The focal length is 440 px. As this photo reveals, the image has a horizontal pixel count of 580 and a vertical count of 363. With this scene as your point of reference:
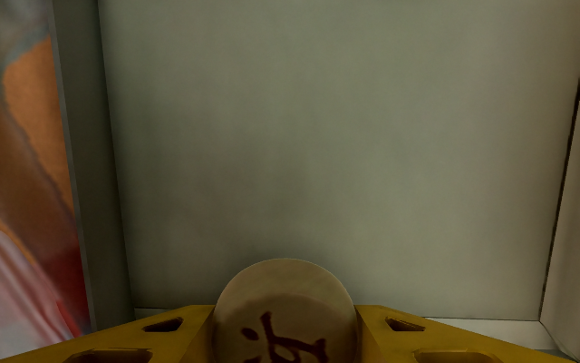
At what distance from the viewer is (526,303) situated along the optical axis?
112 millimetres

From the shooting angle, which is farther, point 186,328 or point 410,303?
point 410,303

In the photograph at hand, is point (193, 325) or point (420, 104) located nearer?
point (193, 325)

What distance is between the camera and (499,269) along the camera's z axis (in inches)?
4.29

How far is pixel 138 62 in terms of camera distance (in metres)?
0.096

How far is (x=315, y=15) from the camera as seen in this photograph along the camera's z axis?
0.307ft

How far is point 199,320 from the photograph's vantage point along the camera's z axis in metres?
0.072

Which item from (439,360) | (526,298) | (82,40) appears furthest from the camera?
(526,298)

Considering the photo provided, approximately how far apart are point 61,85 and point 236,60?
0.035 m

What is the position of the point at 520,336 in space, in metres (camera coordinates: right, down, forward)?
(0.060, 0.040, 0.113)

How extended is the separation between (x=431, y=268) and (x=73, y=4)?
0.322 feet

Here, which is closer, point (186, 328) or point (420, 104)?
point (186, 328)

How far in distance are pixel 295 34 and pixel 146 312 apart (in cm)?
7.8

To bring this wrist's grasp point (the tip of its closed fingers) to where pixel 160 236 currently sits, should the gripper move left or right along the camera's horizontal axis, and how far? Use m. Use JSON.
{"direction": "left", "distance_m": 0.031}

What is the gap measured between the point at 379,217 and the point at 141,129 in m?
0.059

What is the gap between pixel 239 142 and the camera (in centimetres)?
10.1

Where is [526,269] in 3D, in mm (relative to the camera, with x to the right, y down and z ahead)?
(59, 22, 109)

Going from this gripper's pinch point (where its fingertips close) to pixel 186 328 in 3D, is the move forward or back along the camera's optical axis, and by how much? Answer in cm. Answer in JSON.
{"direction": "back", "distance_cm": 1.6}

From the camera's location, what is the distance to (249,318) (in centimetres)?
7.2

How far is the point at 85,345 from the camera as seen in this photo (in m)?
0.062

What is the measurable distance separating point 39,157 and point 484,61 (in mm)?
105

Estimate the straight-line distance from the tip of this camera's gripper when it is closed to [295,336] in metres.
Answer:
0.012

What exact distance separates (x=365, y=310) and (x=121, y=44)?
75 millimetres

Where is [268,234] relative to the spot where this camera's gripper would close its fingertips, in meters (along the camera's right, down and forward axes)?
(-0.004, -0.016, 0.022)

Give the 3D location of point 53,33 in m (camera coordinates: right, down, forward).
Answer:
(-0.043, -0.027, 0.079)

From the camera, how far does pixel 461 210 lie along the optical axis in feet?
0.345

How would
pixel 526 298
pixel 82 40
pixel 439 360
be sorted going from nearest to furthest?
pixel 439 360 < pixel 82 40 < pixel 526 298
